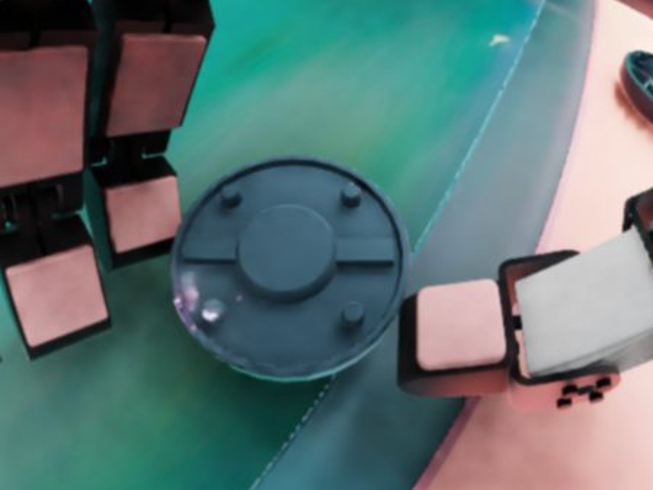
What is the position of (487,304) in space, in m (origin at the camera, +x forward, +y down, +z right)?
(0.093, 0.015, 0.038)

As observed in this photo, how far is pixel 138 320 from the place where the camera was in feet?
0.442

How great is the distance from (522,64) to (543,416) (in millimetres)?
196

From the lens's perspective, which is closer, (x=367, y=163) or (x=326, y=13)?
(x=367, y=163)

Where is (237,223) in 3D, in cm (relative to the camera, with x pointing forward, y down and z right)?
(12.2, -0.6, -2.6)

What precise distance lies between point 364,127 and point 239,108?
0.061m

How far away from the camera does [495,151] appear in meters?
0.176

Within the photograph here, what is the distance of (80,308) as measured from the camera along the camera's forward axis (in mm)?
93

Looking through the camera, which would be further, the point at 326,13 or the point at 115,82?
the point at 326,13

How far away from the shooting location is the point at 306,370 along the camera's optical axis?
102 mm

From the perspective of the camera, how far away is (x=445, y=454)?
0.366 feet

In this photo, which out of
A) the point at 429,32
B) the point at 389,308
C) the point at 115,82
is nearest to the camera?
the point at 115,82

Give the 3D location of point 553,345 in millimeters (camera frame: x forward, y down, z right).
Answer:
(84, 24, 51)

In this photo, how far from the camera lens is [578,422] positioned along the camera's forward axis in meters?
0.113

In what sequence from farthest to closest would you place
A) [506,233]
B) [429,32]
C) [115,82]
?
[429,32] > [506,233] > [115,82]

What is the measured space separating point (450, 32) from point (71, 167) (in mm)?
231

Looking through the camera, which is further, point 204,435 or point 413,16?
point 413,16

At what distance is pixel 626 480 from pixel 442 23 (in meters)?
0.261

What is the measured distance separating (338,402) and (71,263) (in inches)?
3.35

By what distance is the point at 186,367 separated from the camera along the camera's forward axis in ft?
0.419

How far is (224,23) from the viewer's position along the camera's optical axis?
0.231 m

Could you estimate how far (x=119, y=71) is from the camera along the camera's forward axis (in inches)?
3.28

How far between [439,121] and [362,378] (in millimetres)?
123
